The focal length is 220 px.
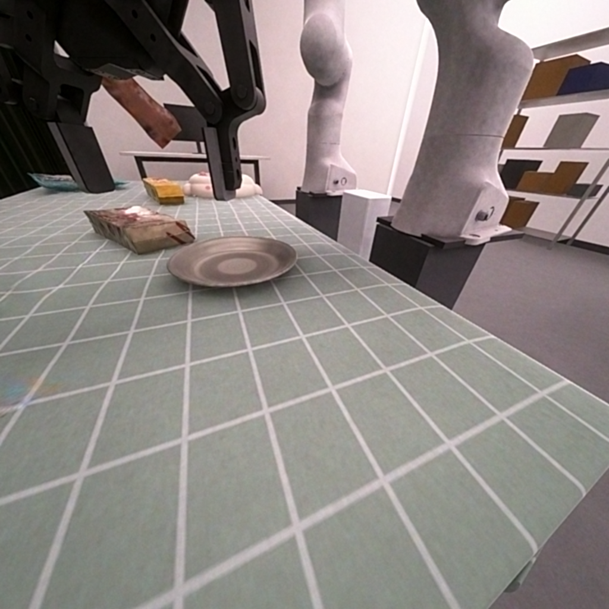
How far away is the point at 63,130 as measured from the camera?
0.13 m

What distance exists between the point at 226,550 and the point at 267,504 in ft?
0.06

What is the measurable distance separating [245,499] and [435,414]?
0.10 metres

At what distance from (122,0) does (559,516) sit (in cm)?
27.7

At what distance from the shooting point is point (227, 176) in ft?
0.45

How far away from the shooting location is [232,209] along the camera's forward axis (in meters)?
0.52

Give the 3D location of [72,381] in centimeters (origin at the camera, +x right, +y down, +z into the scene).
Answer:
(-13.3, 4.4, 12.7)

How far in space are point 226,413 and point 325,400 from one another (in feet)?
0.17

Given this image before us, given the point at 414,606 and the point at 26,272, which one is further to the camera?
the point at 26,272

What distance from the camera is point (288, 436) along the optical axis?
0.11 meters

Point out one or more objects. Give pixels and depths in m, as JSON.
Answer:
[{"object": "round grey plate", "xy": [236, 259], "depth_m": 0.274}, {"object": "silvery beige packet", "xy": [162, 231], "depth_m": 0.285}, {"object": "teal snack bag", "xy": [55, 182], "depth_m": 0.586}, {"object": "reddish orange spouted pouch", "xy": [137, 106], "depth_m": 0.640}, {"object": "yellow biscuit packet", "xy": [154, 189], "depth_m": 0.512}]

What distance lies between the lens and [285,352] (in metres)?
0.15

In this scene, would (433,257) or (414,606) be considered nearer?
(414,606)

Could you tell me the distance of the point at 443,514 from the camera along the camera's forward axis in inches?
3.34

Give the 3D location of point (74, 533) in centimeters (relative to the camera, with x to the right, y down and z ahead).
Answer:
(-8.1, 8.0, 7.7)

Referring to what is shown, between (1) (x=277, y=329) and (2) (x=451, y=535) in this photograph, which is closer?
(2) (x=451, y=535)

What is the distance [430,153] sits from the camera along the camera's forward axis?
0.34 m

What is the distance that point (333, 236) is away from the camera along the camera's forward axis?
2.782 ft
